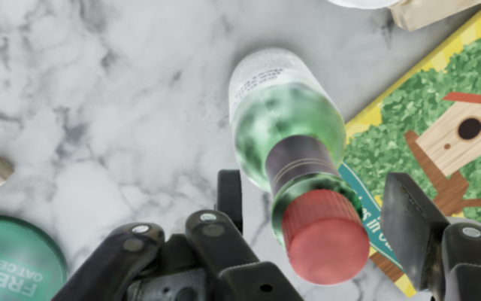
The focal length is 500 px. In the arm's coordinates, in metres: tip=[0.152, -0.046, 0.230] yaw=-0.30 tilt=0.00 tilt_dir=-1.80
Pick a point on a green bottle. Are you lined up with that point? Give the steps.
Green bottle: pixel (285, 139)
Spot straight below the gripper: (270, 88)
Offset right in the image ≈ -0.005 m, ignoring height (the point only appears right of the landing spot because of the viewpoint)
Offset up in the image ≈ 0.011 m, ignoring height (the point only appears below the landing spot because of the viewpoint)
Image right, in the arm's axes = (cos(yaw), sin(yaw)) = (cos(-0.30), sin(-0.30)) = (0.955, -0.296)
Image up, in the arm's axes = (-sin(yaw), cos(yaw)) = (0.296, 0.955)
Move = offset right · image right + offset up · image up = -0.005 · (0.955, -0.296) + 0.011 · (0.296, 0.955) = (-0.002, 0.012) m
Goal = tip + move = (0.152, -0.046) + (-0.002, 0.012) = (0.150, -0.034) m
Distance to move = √((-0.002)² + 0.012²) = 0.012 m
Lined up (within 0.02 m)? 0.012 < 0.02, so yes
